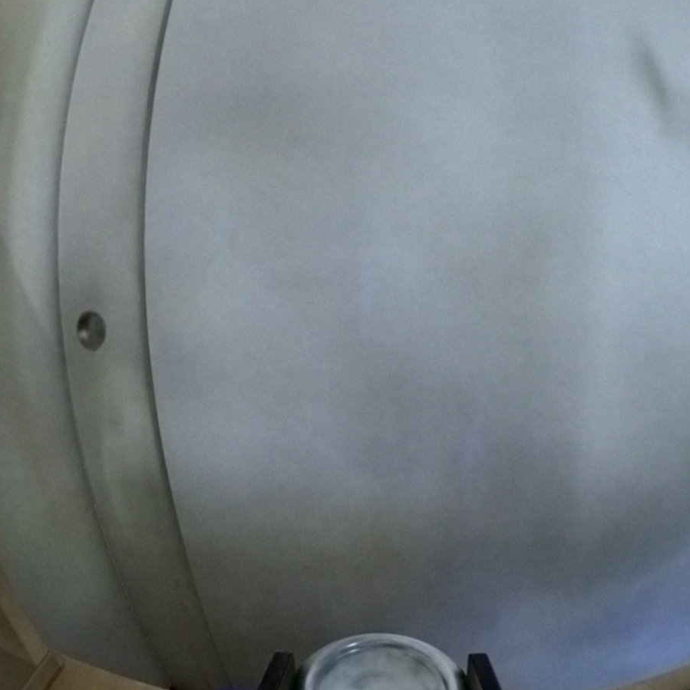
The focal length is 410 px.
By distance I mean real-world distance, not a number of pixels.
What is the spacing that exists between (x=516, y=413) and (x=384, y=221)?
278 mm

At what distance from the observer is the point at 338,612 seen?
1.795 feet

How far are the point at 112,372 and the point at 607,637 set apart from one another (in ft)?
3.22

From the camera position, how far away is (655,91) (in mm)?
381

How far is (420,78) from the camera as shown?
421 millimetres

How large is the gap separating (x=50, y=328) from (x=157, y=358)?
0.24 meters

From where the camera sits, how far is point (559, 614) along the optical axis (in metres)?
0.52

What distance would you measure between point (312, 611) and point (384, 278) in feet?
1.65

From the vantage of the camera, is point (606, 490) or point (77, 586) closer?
point (606, 490)

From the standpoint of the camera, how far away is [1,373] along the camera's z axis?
1.452 ft

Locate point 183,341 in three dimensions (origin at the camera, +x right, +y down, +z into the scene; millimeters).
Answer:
(-204, -6, 500)

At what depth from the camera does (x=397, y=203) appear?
17.67 inches

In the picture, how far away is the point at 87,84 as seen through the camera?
508 mm

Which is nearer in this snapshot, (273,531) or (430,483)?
(430,483)

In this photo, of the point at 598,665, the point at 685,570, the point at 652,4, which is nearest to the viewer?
the point at 652,4

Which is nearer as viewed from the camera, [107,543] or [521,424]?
[521,424]

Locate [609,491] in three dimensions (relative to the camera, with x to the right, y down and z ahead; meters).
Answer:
(0.373, 0.204, 0.475)

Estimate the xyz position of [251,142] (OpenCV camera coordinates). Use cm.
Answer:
(-11.6, -24.4, 45.3)

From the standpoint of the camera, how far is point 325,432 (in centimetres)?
50.0

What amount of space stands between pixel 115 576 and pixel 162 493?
0.858 ft

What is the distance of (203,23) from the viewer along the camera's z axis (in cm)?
43.1

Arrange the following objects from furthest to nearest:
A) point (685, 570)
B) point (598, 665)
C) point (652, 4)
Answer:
1. point (598, 665)
2. point (685, 570)
3. point (652, 4)

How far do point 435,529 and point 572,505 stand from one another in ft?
0.65
